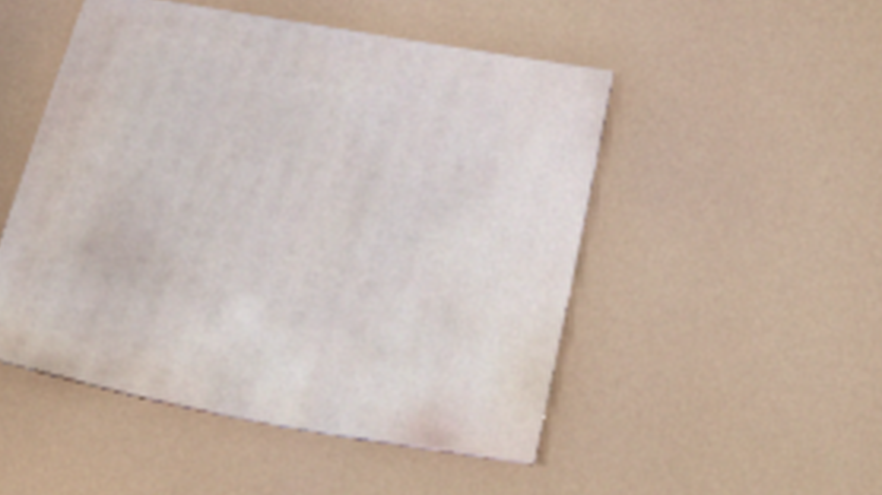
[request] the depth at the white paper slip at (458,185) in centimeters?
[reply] 27.4
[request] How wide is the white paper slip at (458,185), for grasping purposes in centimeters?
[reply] 10.9
